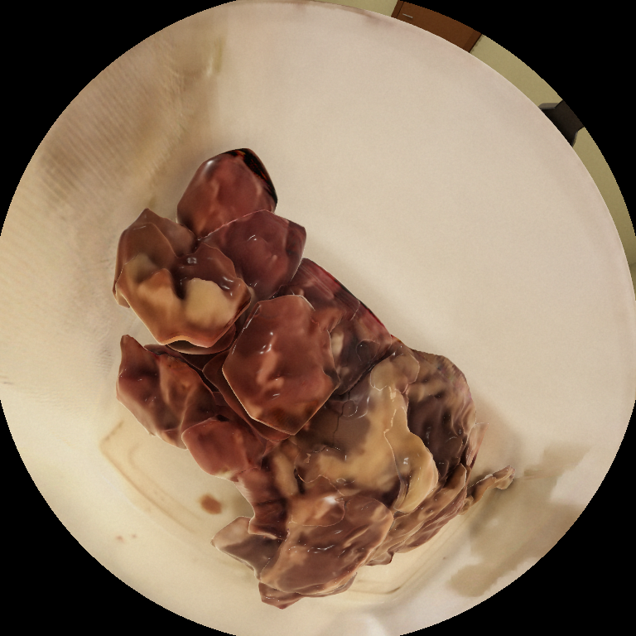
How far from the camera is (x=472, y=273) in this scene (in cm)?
8.8

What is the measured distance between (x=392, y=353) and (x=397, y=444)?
53mm

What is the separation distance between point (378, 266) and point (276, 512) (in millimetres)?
167

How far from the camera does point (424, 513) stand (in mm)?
91

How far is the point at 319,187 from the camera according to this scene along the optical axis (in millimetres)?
109

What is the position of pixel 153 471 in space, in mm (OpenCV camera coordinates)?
(-123, 115, 110)

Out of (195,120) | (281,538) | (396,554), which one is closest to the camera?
(195,120)

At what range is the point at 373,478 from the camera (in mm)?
96

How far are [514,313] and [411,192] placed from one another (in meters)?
0.08

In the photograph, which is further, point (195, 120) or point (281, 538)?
point (281, 538)

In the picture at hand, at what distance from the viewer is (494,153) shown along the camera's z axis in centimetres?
4.3

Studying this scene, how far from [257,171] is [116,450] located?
0.22 metres

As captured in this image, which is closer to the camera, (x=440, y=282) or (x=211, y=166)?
(x=211, y=166)

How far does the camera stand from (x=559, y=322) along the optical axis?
0.208 ft

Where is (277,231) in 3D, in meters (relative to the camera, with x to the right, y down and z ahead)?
(-0.019, -0.040, 0.098)

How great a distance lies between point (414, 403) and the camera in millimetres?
118

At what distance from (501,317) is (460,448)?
9.2 cm

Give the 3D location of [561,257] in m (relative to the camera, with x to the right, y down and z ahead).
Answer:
(0.093, -0.023, 0.047)

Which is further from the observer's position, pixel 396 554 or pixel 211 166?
pixel 396 554

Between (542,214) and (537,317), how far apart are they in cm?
5.4

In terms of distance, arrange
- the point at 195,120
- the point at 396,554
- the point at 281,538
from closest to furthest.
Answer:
the point at 195,120, the point at 281,538, the point at 396,554

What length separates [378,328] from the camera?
123mm

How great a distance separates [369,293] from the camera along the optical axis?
0.15m
